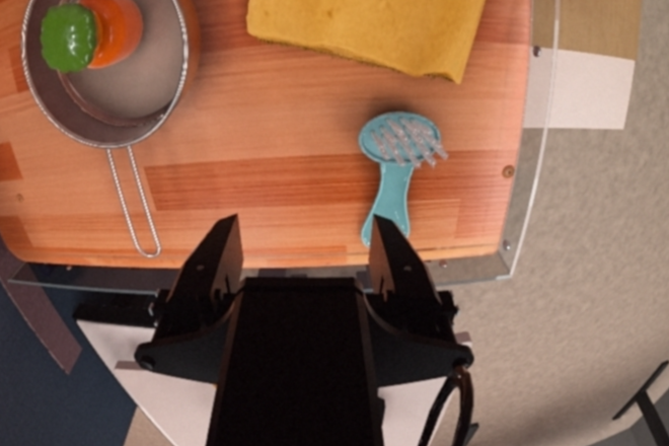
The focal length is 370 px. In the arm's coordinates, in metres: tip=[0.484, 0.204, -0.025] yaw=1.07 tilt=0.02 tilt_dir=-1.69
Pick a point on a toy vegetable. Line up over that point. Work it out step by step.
Toy vegetable: at (81, 39)
Going straight down, the gripper lands at: (309, 173)
Error right in the picture: about -0.095 m
Error up in the picture: about 0.087 m
Picture right, in the arm's axes = (cos(yaw), sin(yaw)) = (cos(1.07), sin(1.07)) = (0.480, 0.877)
Picture up, in the arm's axes = (-sin(yaw), cos(yaw)) = (-0.877, 0.480)
Move = error right * picture right + error up * picture up = -0.095 * (0.480, 0.877) + 0.087 * (-0.877, 0.480) = (-0.122, -0.042) m
Target = tip + move = (0.484, 0.204) + (-0.122, -0.042) = (0.362, 0.162) m
Distance to move = sqrt((-0.122)^2 + (-0.042)^2) = 0.129 m
Already lined up (within 0.02 m)? 0.129 >= 0.02, so no
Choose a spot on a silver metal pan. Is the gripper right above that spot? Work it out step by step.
Silver metal pan: at (71, 100)
Going straight down, the gripper lands at: (309, 173)
Error right in the picture: about -0.139 m
Error up in the picture: about 0.052 m
Picture right, in the arm's axes = (cos(yaw), sin(yaw)) = (cos(1.07), sin(1.07)) = (0.480, 0.877)
Picture up, in the arm's axes = (-sin(yaw), cos(yaw)) = (-0.877, 0.480)
Move = error right * picture right + error up * picture up = -0.139 * (0.480, 0.877) + 0.052 * (-0.877, 0.480) = (-0.112, -0.097) m
Target = tip + move = (0.484, 0.204) + (-0.112, -0.097) = (0.372, 0.107) m
Distance to move = sqrt((-0.112)^2 + (-0.097)^2) = 0.148 m
Lined up (within 0.02 m)? 0.148 >= 0.02, so no
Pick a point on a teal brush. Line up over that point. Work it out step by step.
Teal brush: at (405, 147)
Going straight down, the gripper lands at: (309, 173)
Error right in the picture: about 0.046 m
Error up in the picture: about 0.029 m
Picture right, in the arm's axes = (cos(yaw), sin(yaw)) = (cos(1.07), sin(1.07)) = (0.480, 0.877)
Picture up, in the arm's axes = (-sin(yaw), cos(yaw)) = (-0.877, 0.480)
Move = error right * picture right + error up * picture up = 0.046 * (0.480, 0.877) + 0.029 * (-0.877, 0.480) = (-0.003, 0.054) m
Target = tip + move = (0.484, 0.204) + (-0.003, 0.054) = (0.481, 0.258) m
Distance to move = sqrt((-0.003)^2 + 0.054^2) = 0.054 m
Already lined up (within 0.02 m)? 0.054 >= 0.02, so no
